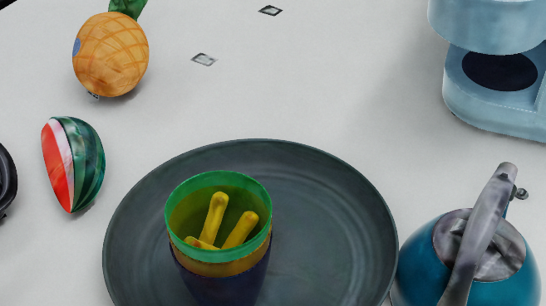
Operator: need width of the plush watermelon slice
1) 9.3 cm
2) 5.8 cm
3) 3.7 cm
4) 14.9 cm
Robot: 2)
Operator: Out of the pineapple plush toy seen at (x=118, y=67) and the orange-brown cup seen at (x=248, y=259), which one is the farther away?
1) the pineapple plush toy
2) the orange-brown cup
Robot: 1)
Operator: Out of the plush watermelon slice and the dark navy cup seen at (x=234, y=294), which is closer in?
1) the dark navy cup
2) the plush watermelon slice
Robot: 1)
